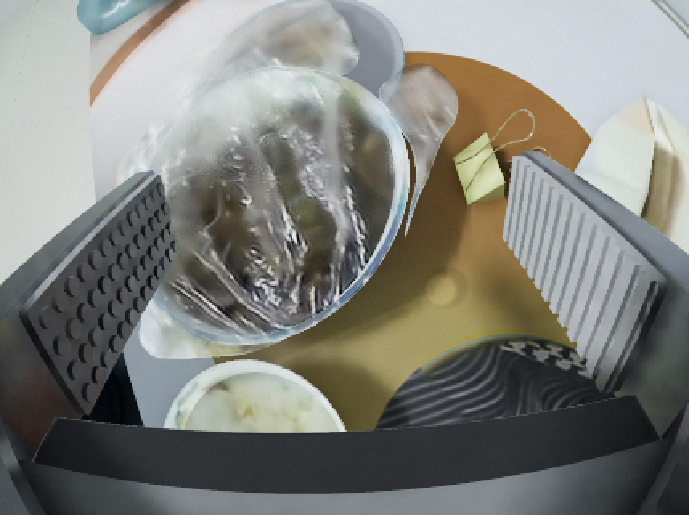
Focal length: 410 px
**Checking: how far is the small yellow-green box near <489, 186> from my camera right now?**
244 millimeters.

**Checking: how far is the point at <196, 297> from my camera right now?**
209 millimeters.

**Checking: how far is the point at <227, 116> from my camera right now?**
235 millimeters.

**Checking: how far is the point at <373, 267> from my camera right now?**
198 millimeters.

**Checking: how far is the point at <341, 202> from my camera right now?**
205 millimeters.

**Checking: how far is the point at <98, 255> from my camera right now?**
61 millimeters.

